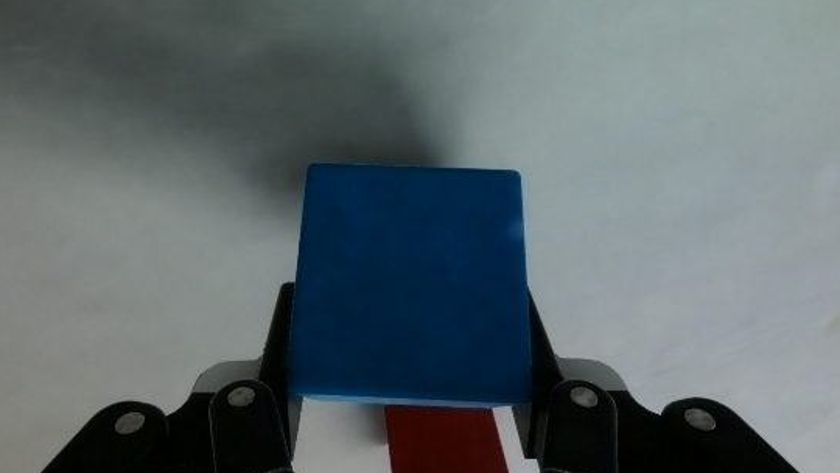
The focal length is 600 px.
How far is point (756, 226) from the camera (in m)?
0.23
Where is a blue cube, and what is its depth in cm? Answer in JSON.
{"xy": [371, 274], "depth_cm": 12.8}
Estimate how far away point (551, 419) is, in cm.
10.6
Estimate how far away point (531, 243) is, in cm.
22.0
